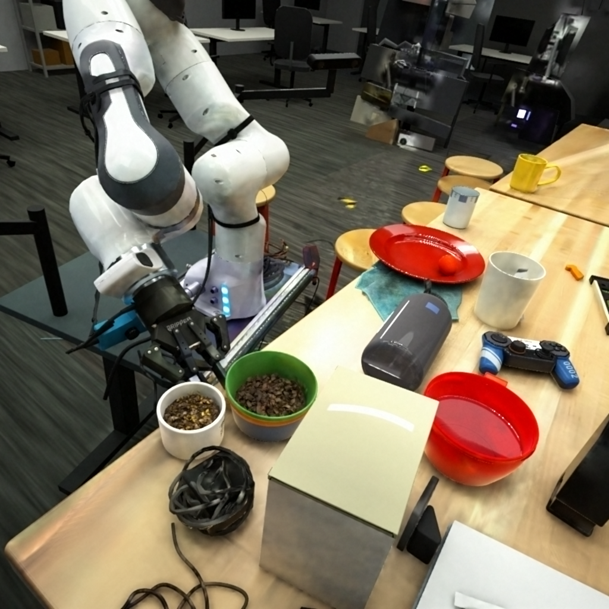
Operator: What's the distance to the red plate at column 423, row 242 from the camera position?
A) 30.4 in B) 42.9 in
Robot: B)
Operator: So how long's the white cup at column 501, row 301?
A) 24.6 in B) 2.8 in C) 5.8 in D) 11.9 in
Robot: C)
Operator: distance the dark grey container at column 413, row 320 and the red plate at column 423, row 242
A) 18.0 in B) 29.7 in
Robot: A)
